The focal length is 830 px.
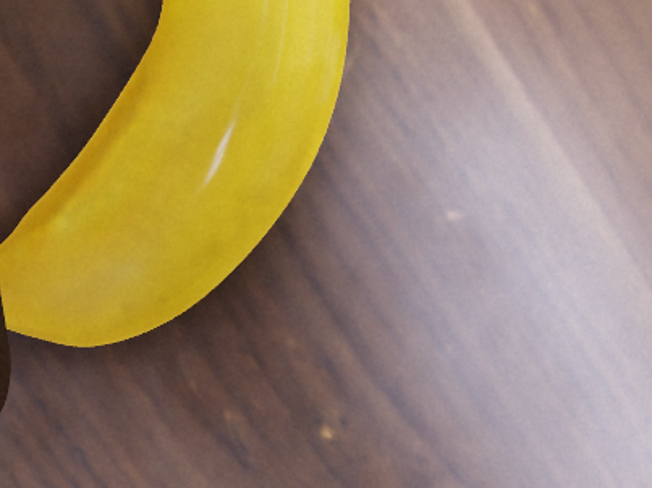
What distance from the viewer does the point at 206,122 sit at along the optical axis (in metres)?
0.144

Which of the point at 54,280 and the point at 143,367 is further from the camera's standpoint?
the point at 143,367

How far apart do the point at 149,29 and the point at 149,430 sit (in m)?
0.088

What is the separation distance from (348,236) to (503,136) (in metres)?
0.040

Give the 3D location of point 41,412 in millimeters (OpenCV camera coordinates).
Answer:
(-63, 37, 183)

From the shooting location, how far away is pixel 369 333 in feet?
0.602

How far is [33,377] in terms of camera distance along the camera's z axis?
182 millimetres

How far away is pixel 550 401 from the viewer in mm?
186

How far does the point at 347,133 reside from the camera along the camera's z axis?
0.590 feet

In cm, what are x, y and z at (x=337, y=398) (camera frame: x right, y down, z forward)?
(0.2, 3.4, 18.5)

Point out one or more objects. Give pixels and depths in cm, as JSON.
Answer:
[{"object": "banana", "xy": [112, 220], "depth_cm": 14.8}]

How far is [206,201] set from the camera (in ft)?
0.482

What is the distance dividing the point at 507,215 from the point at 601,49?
0.136 ft

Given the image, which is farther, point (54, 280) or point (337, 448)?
point (337, 448)

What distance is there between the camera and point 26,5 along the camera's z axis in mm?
175

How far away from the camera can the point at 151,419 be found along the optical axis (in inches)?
7.23

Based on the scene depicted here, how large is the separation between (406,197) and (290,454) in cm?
6.3
